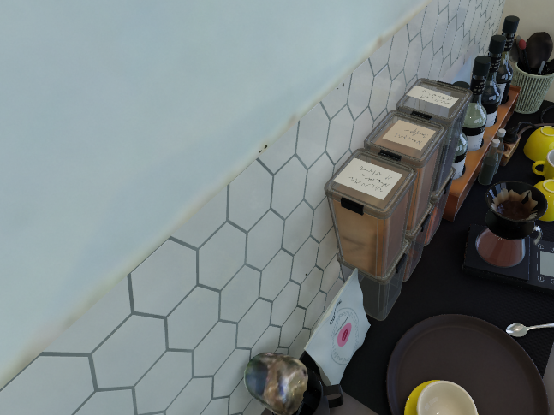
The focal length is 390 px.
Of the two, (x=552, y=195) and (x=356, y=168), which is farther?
(x=552, y=195)

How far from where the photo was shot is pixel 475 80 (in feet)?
2.698

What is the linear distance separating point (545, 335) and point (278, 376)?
52.1 cm

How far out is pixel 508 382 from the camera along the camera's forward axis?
65.3cm

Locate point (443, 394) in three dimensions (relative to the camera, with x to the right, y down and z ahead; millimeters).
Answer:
(290, 325, 641)

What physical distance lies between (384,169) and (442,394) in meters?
0.409

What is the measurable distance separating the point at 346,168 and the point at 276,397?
0.378 m

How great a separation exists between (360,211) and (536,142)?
0.748 metres

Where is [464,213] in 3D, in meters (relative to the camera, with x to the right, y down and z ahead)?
(0.473, 0.016, 0.917)

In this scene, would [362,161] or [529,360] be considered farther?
[529,360]

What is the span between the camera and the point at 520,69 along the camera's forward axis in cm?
103.7

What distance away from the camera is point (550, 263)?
2.507ft

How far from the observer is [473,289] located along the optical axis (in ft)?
2.575

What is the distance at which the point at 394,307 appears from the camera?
799 mm

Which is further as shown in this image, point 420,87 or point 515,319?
point 515,319

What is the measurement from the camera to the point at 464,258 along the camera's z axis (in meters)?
0.816

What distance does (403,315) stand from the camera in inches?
30.84
